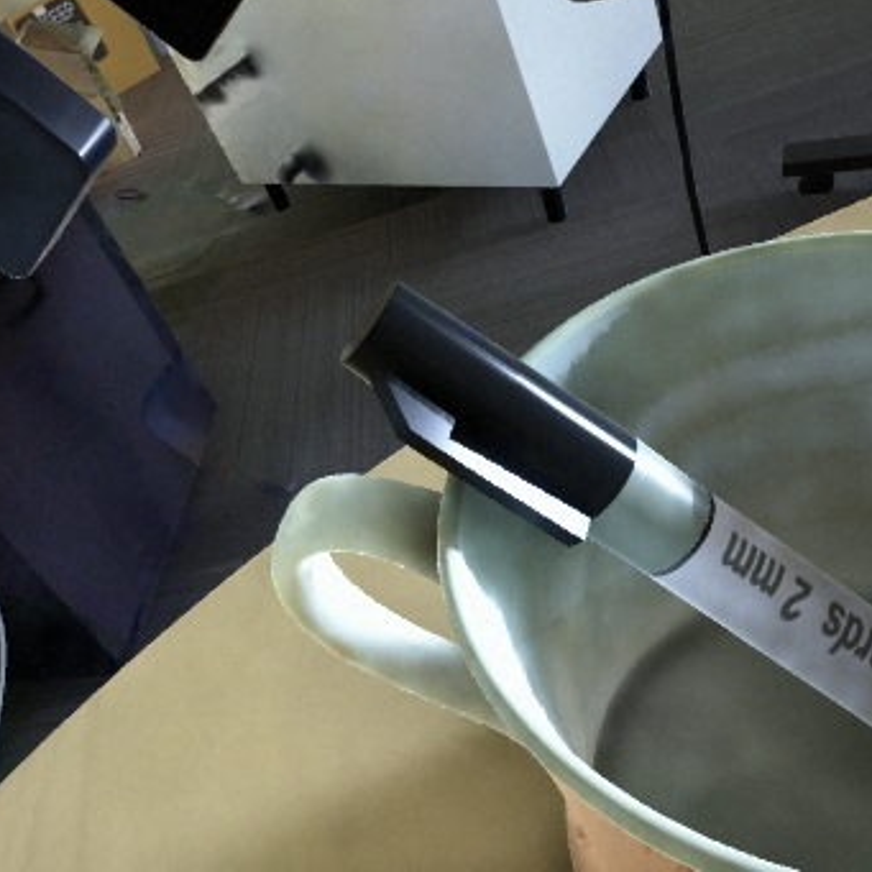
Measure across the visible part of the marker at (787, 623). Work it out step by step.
Real size ≈ 1.4 cm
Endpoints: (767, 654), (823, 571)
Apparent size = √((823 - 767)² + (654 - 571)²) = 100 px
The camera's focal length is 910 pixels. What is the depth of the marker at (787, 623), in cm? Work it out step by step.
Depth = focal length · real size / apparent size = 910 · 1.4 / 100 = 12.7 cm
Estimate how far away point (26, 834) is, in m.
0.220
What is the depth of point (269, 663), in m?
0.229
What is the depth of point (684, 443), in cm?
15.2
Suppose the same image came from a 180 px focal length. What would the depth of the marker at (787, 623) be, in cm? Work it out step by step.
Depth = focal length · real size / apparent size = 180 · 1.4 / 100 = 2.5 cm
